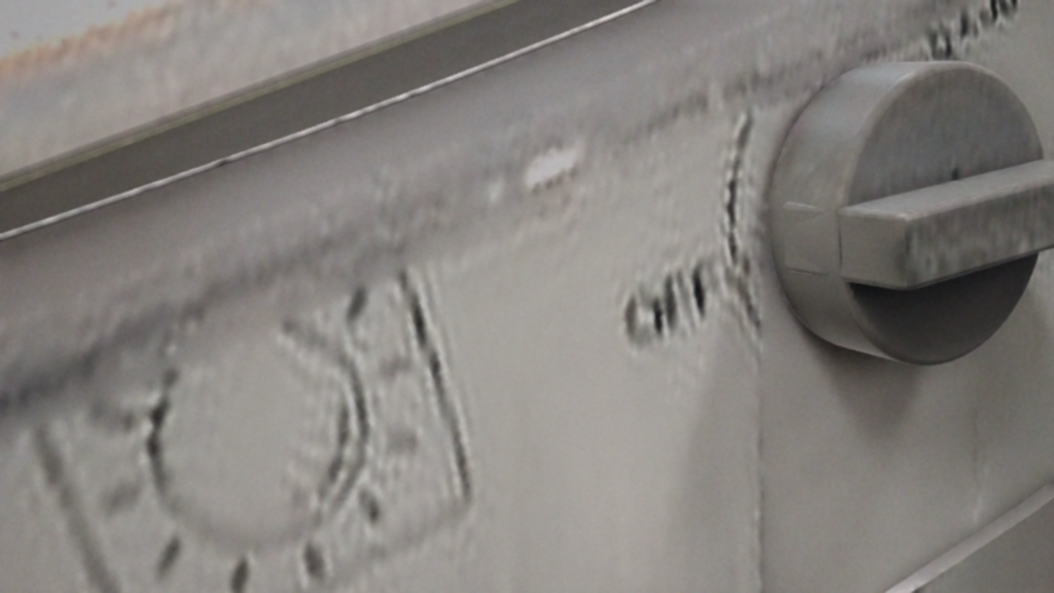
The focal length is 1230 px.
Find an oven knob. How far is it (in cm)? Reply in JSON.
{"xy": [893, 225], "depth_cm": 14.4}
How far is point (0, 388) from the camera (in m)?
0.117
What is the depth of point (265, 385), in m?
0.131
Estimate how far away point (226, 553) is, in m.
0.131
